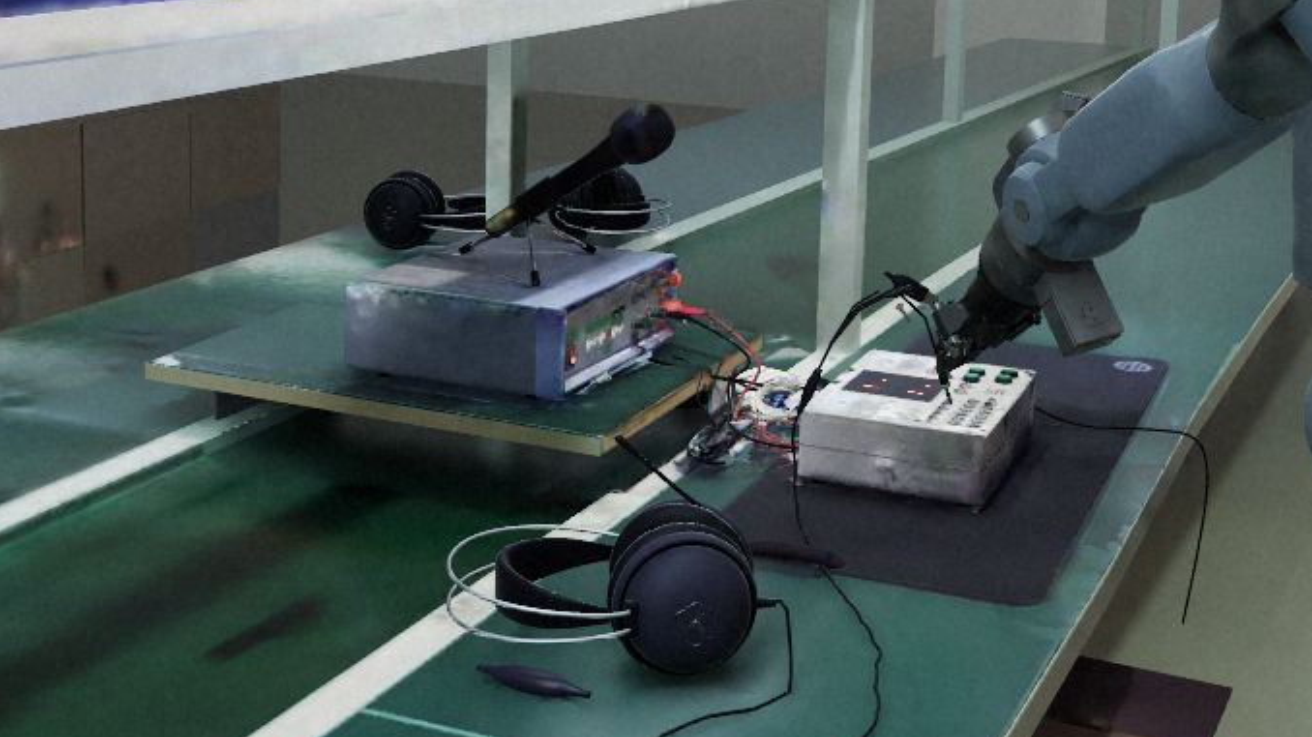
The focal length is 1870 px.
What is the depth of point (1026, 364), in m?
2.12
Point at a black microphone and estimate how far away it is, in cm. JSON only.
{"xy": [649, 140], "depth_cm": 175.9}
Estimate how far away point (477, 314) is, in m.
1.71
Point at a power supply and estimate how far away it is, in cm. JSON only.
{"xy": [492, 329], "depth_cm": 170.0}
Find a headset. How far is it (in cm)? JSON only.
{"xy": [391, 213], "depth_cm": 258.9}
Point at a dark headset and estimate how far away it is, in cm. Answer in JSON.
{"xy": [680, 544], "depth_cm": 128.4}
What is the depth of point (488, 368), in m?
1.71
